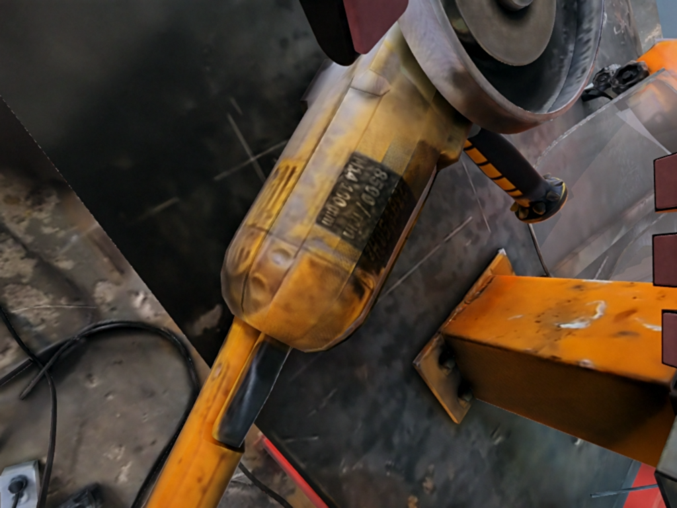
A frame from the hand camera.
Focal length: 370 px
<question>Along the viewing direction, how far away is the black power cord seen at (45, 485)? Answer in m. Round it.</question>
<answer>0.51</answer>
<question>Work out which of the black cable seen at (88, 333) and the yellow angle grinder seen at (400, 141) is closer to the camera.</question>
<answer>yellow angle grinder</answer>
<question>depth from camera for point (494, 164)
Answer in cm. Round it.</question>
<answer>34</answer>
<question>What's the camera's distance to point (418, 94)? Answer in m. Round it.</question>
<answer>0.23</answer>
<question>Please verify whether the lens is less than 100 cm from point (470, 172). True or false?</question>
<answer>True.</answer>
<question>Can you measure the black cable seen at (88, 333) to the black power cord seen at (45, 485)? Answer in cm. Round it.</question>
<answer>52</answer>
